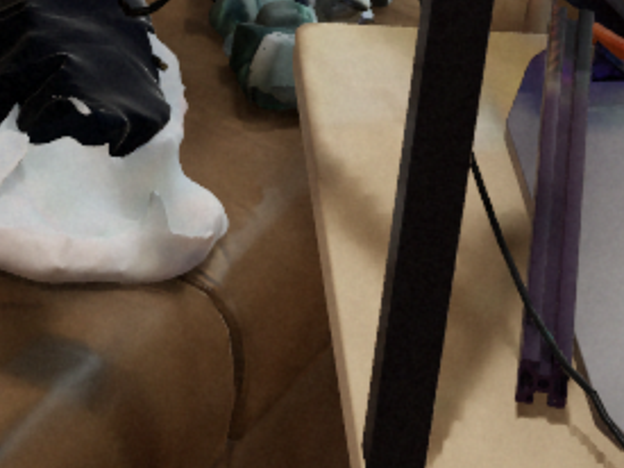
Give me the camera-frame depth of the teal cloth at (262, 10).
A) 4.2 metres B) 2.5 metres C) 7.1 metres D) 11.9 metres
B
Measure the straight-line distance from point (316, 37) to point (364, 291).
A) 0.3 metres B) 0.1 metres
A
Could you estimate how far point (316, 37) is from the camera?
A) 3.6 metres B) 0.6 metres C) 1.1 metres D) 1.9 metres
D
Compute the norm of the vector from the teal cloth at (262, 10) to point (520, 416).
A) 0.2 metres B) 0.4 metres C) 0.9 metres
C
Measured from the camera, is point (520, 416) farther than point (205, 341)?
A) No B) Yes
A
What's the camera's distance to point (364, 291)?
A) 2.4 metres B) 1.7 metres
B
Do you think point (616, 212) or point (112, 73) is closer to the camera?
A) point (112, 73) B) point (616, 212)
B
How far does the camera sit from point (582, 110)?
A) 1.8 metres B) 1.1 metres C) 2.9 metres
A
